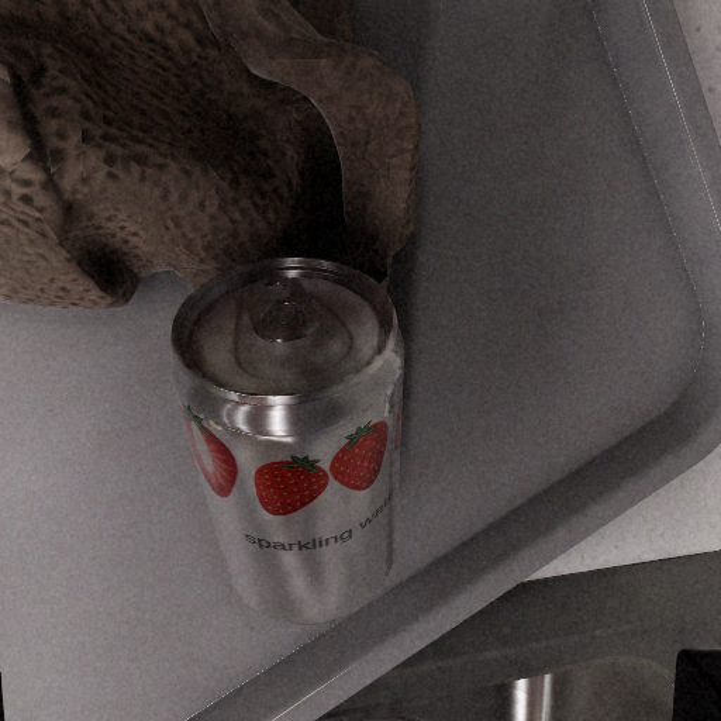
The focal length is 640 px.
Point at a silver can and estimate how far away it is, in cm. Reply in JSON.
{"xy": [317, 545], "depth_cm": 16.7}
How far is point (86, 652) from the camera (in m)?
0.230
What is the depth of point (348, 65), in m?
0.137
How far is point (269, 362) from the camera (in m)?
0.144
